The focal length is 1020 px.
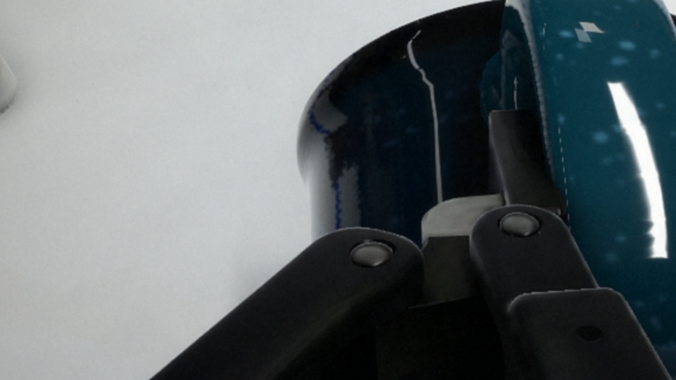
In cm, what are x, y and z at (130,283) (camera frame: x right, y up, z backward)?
(-5.6, -2.5, -28.5)

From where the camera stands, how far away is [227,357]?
0.102m

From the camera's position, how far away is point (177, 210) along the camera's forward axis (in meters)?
0.294

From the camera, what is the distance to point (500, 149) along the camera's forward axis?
15.0 centimetres

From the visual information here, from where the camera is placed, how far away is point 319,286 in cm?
11.3

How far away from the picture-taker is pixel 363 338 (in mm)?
118

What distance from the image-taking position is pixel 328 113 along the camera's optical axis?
21.2 centimetres

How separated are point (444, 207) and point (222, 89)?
0.181 metres

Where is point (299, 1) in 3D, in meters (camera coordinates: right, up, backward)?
(-0.012, 0.060, -0.324)

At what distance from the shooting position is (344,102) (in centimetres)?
20.7

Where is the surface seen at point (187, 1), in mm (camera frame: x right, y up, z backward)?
(-47, 59, -326)

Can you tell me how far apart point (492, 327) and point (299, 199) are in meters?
0.174

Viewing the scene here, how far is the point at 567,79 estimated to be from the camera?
5.67 inches

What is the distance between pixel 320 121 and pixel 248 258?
8.1 cm

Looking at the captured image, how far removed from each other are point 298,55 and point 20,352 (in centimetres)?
11.6

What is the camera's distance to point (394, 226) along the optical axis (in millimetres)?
184
